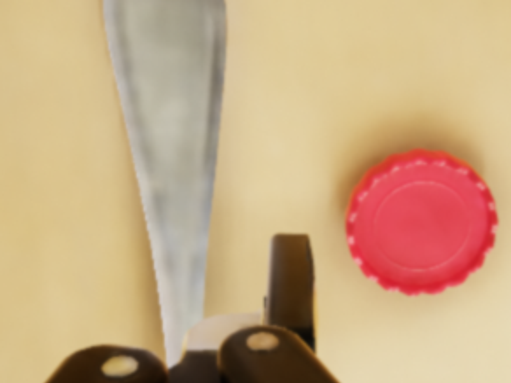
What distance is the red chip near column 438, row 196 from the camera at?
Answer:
Approximately 18.9 cm.
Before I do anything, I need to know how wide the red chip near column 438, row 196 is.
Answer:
Looks like 3.2 cm.
